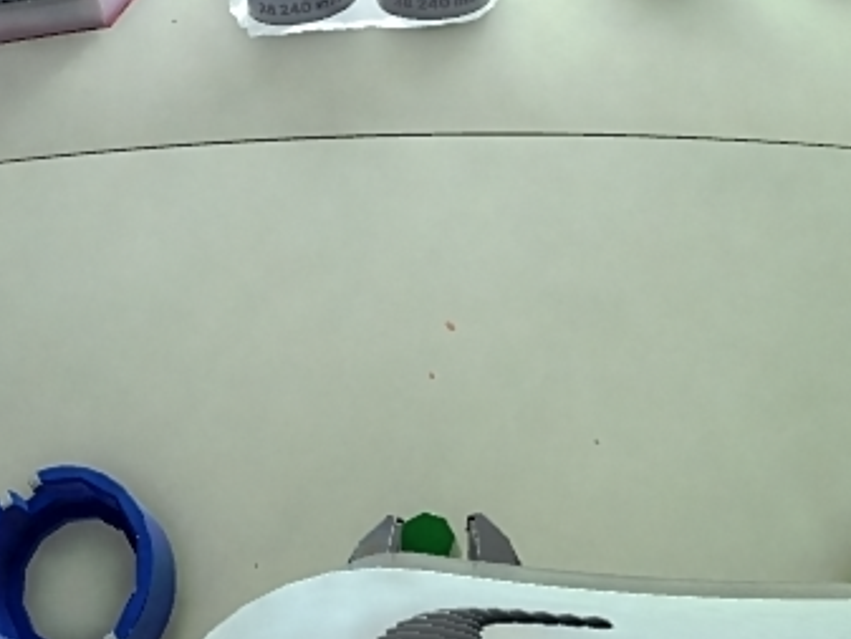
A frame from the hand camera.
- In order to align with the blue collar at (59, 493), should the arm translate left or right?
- To reach the blue collar at (59, 493), the hand has to go left.
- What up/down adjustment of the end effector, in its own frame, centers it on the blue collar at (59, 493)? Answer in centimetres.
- The TCP, moving up or down in the gripper's own frame to center on the blue collar at (59, 493), needs to go 4.2 centimetres down.
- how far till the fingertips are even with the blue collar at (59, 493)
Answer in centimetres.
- Along the tool axis, the blue collar at (59, 493) sits beyond the tool tip by 5.0 centimetres.
